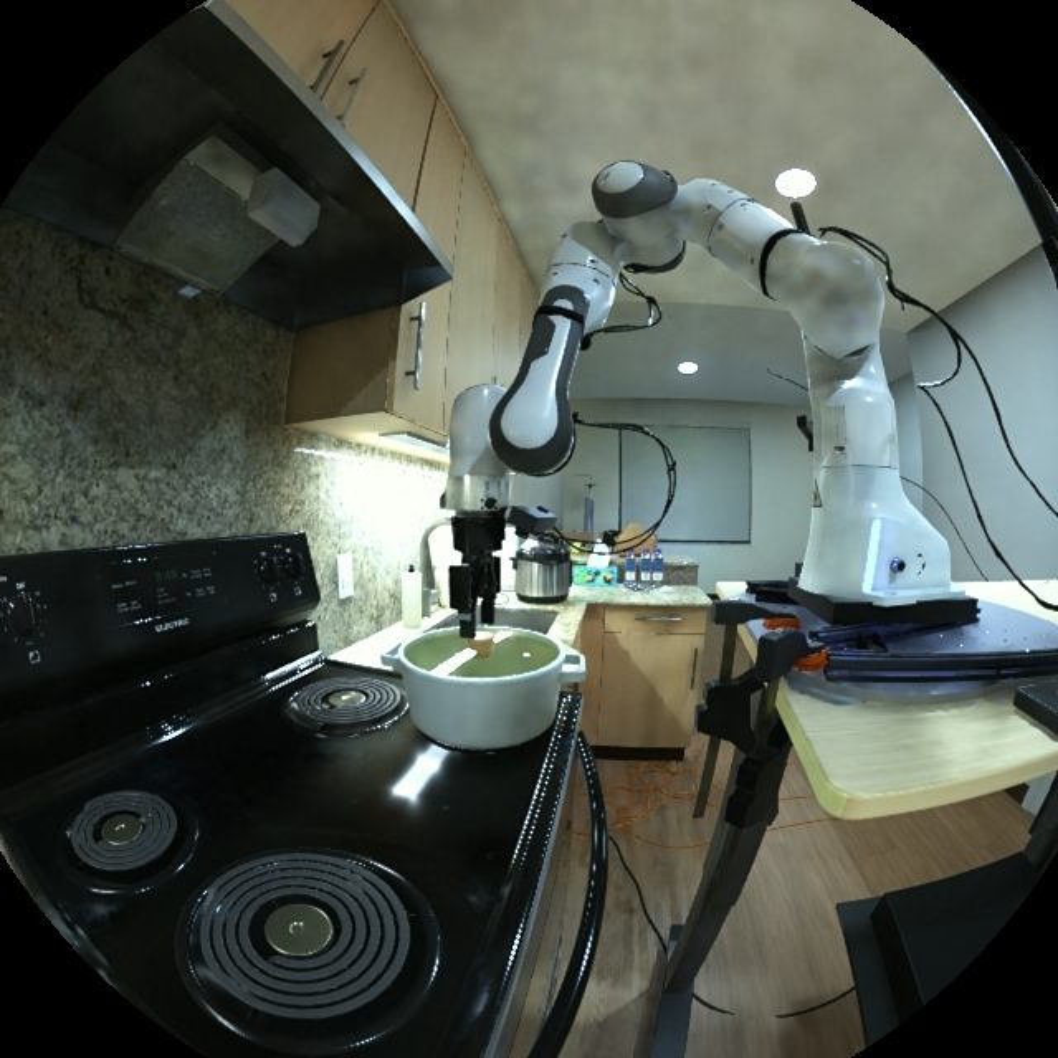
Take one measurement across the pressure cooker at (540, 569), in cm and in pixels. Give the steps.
Real size ≈ 24.9 cm
Endpoints: (512, 569), (571, 569)
Size in pixels = 571 − 512 = 59 px
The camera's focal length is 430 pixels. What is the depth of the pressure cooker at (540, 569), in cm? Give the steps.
Depth = focal length × real size ÷ size in pixels = 430 × 24.9 ÷ 59 = 181.5 cm
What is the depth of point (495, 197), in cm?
131.7
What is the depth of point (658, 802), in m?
1.51
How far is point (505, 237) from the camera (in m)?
1.50
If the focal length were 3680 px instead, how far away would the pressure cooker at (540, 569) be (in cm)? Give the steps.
Depth = focal length × real size ÷ size in pixels = 3680 × 24.9 ÷ 59 = 1553.1 cm
